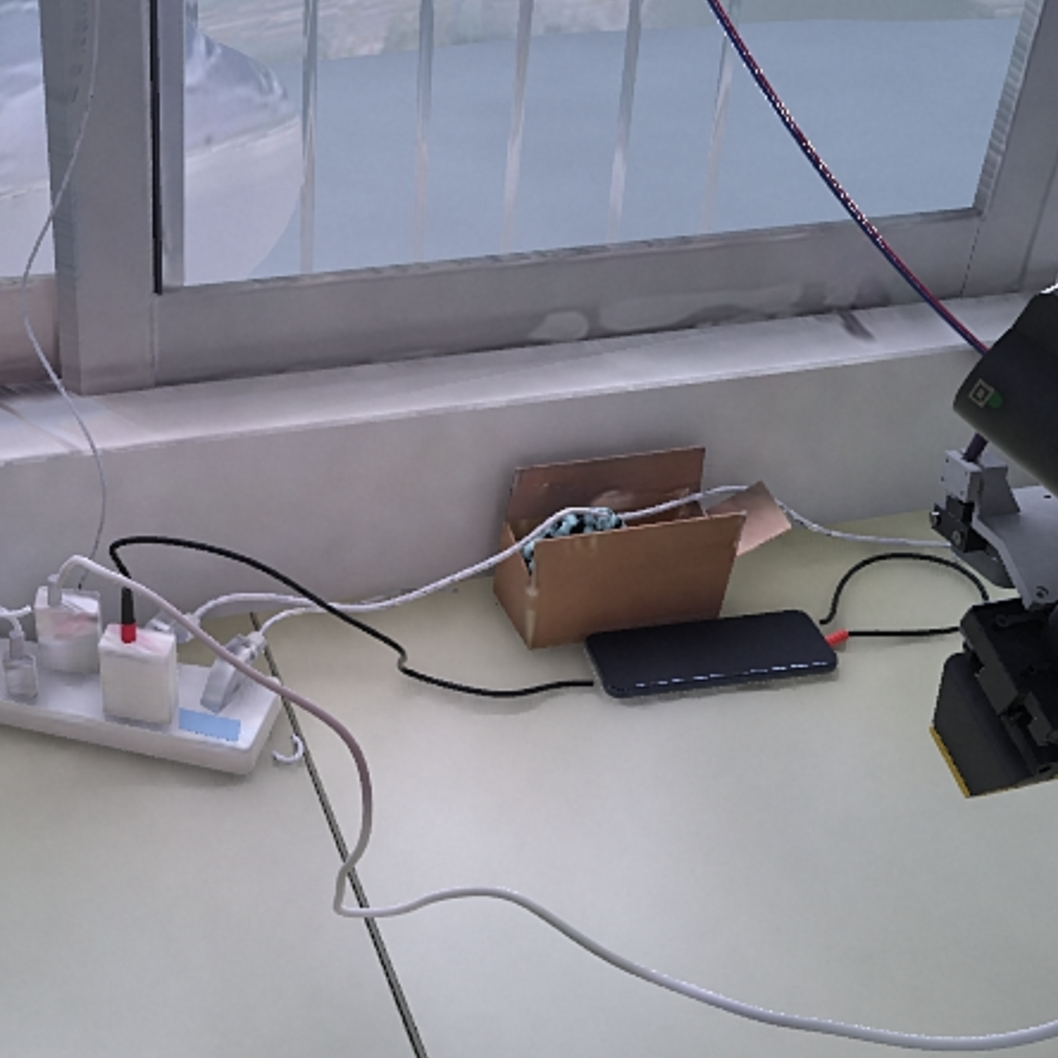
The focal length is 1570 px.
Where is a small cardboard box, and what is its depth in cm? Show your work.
Position in the image: (694, 565)
Endpoints: (505, 611), (767, 542)
Apparent span = √((767 − 505)² + (611 − 542)²) = 271 px
True span ≈ 17.5 cm
Depth = focal length × true span ÷ apparent span = 1570 × 17.5 ÷ 271 = 101.4 cm
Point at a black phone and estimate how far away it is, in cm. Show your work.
Position in the image: (794, 637)
Endpoints: (593, 667), (847, 637)
Apparent span = √((847 − 593)² + (667 − 637)²) = 256 px
True span ≈ 17.4 cm
Depth = focal length × true span ÷ apparent span = 1570 × 17.4 ÷ 256 = 106.7 cm
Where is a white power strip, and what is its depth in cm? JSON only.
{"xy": [191, 737], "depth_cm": 92.2}
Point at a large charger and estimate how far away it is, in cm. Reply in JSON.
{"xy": [144, 694], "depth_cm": 92.1}
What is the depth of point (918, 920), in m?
0.835
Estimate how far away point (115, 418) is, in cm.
99.6
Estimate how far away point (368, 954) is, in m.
0.815
